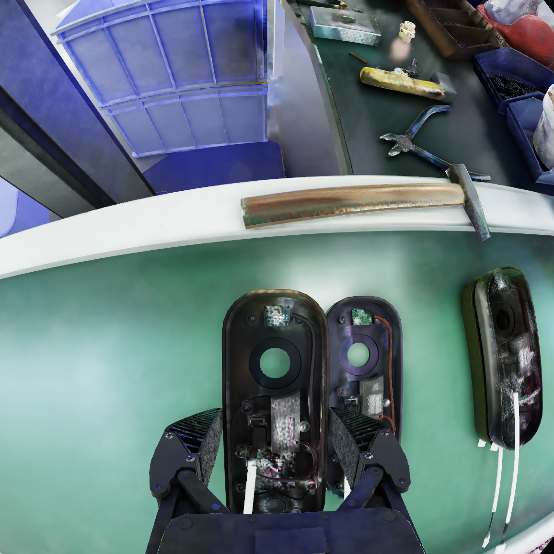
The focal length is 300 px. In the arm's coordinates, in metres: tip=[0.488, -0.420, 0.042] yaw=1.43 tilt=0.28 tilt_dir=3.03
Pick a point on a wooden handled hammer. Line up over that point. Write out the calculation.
Wooden handled hammer: at (384, 196)
Spot straight below the gripper: (273, 396)
Error right in the image ≈ 0.102 m
Error up in the image ≈ 0.178 m
Image right, in the arm's axes = (cos(yaw), sin(yaw)) = (cos(1.43), sin(1.43)) = (0.140, 0.990)
Image up, in the arm's axes = (-sin(yaw), cos(yaw)) = (-0.990, 0.140)
Move = error right * image right + error up * image up = 0.102 * (0.140, 0.990) + 0.178 * (-0.990, 0.140) = (-0.162, 0.126) m
Target = tip + move = (0.488, -0.420) + (-0.162, 0.126) = (0.326, -0.294) m
Length of the move = sqrt((-0.162)^2 + 0.126^2) = 0.205 m
Already lined up (within 0.02 m)? 0.205 >= 0.02, so no
